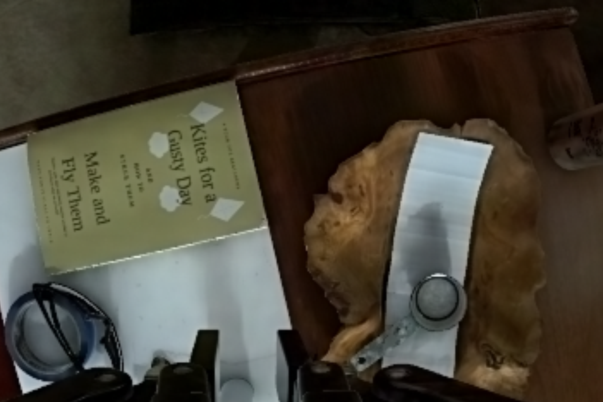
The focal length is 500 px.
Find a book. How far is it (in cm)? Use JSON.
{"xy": [186, 174], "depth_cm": 44.2}
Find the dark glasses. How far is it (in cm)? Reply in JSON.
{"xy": [85, 306], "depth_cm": 43.9}
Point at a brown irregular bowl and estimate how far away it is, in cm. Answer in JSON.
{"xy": [495, 243], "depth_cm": 43.5}
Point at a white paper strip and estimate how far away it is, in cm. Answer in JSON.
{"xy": [428, 186], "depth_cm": 43.9}
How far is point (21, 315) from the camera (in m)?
0.465
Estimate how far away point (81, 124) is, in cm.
45.4
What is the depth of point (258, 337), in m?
0.464
